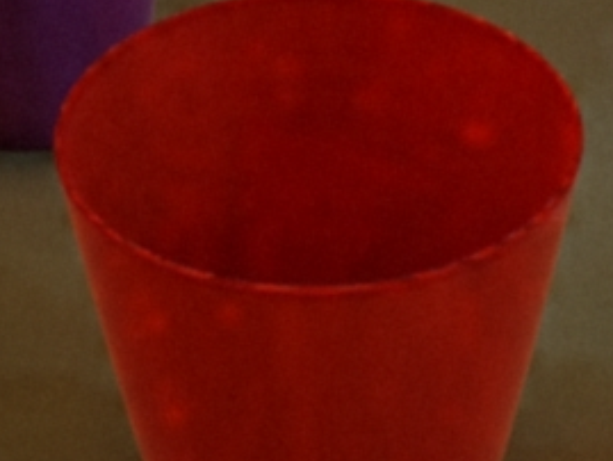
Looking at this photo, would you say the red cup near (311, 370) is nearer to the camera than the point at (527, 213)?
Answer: Yes.
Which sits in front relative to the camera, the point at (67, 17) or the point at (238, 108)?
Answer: point at (238, 108)
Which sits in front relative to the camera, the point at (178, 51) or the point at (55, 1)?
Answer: point at (178, 51)
